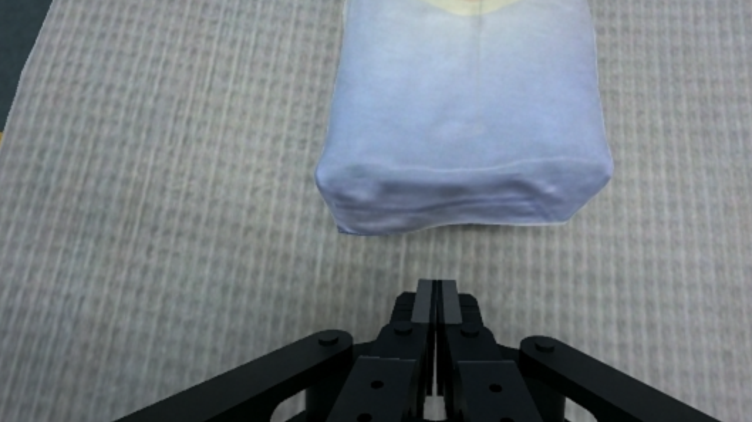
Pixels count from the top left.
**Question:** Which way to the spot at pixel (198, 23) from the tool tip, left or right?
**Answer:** Left

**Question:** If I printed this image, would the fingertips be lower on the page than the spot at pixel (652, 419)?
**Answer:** No

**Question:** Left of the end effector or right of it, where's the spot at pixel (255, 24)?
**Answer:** Left

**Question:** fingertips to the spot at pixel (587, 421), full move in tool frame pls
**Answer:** 7.8 cm to the right, 8.5 cm down and 5.6 cm forward

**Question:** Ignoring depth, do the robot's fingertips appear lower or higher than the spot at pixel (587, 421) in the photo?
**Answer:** Higher

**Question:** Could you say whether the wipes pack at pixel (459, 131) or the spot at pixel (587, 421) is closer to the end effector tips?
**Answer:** The wipes pack

